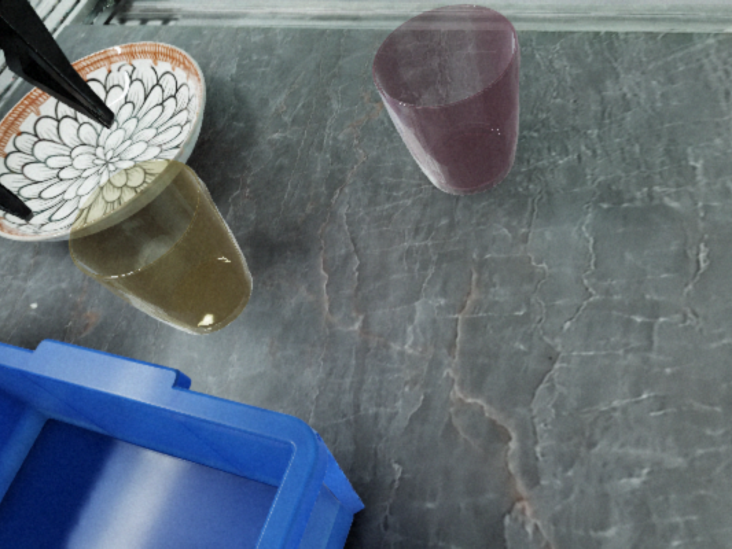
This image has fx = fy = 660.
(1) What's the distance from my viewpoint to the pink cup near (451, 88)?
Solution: 43.4 cm
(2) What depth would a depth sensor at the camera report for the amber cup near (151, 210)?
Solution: 42.2 cm
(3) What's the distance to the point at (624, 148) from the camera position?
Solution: 41.2 cm
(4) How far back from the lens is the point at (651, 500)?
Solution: 30.4 cm
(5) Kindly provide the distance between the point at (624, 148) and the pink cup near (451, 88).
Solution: 11.6 cm
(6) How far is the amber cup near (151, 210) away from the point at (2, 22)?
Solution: 12.8 cm
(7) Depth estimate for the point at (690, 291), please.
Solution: 35.1 cm
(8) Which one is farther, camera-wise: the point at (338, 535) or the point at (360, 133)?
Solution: the point at (360, 133)
